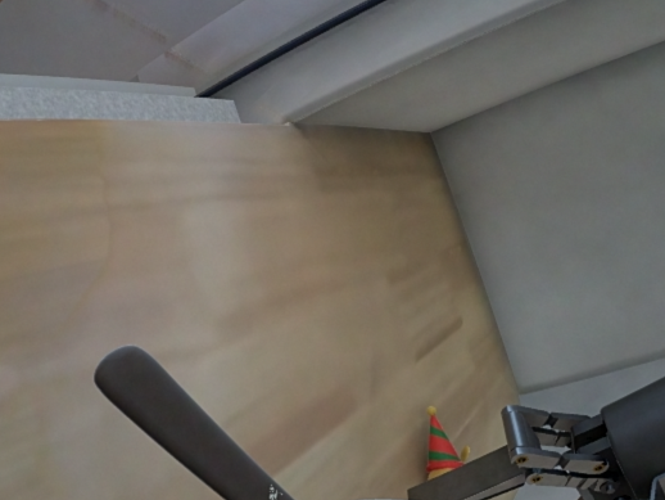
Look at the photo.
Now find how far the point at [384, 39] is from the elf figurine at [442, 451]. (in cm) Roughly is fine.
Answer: Roughly 30 cm in a straight line.
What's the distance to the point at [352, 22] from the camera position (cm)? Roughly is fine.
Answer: Looks like 45 cm.
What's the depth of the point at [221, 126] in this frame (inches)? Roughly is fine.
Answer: About 16 in.
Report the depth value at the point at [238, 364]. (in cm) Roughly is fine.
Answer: It's 35 cm away.
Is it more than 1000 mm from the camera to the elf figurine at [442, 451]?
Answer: no
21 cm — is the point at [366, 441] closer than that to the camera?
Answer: no
